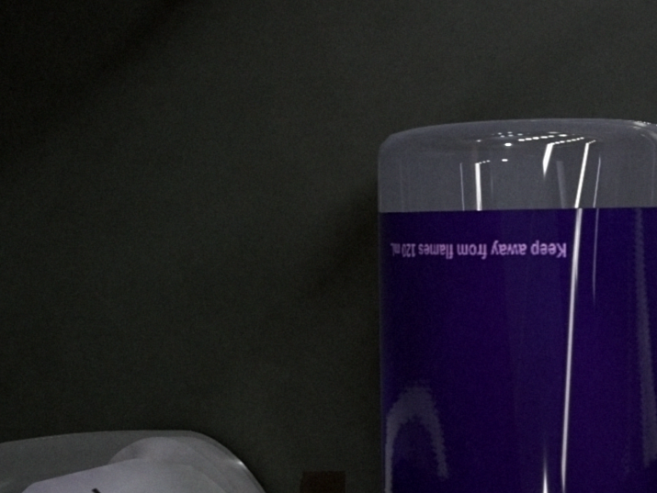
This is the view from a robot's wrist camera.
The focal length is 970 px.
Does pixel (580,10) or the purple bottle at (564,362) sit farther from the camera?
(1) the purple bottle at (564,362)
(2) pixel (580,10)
2

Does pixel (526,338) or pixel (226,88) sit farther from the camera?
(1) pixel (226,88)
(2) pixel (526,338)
1

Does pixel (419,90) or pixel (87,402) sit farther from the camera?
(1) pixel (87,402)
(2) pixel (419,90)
1

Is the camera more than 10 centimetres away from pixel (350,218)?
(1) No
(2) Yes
2

